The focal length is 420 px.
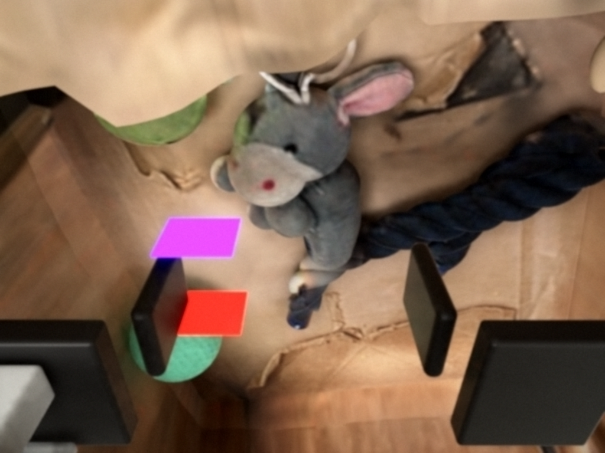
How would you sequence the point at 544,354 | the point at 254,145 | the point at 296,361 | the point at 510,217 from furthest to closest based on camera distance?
1. the point at 296,361
2. the point at 510,217
3. the point at 254,145
4. the point at 544,354

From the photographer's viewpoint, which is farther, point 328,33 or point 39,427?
point 39,427

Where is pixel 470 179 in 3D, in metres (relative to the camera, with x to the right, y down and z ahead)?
(0.070, -0.020, 0.177)

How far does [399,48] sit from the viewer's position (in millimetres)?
150

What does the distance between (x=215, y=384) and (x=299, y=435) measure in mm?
61

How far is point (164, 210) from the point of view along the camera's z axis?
192 mm

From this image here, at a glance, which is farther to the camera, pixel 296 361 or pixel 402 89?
pixel 296 361

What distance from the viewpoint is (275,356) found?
0.24 m

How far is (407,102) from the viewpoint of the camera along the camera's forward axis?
0.525 feet

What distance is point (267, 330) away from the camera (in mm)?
233

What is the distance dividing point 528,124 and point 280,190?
0.326 feet

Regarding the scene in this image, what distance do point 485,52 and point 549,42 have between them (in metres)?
0.02

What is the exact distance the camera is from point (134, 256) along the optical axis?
0.21m

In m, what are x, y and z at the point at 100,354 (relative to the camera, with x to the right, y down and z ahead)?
(-0.034, 0.022, 0.072)

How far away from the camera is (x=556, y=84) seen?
0.505ft

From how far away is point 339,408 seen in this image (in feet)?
0.81

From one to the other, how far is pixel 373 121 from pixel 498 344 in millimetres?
113
